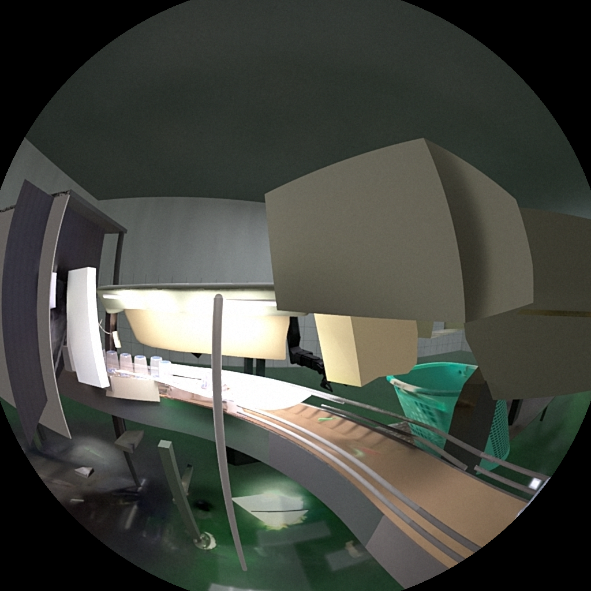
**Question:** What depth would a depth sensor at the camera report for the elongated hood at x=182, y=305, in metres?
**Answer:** About 0.492 metres.

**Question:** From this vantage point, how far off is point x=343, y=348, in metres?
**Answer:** 0.482 metres or so.

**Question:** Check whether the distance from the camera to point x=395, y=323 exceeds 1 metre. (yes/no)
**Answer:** no

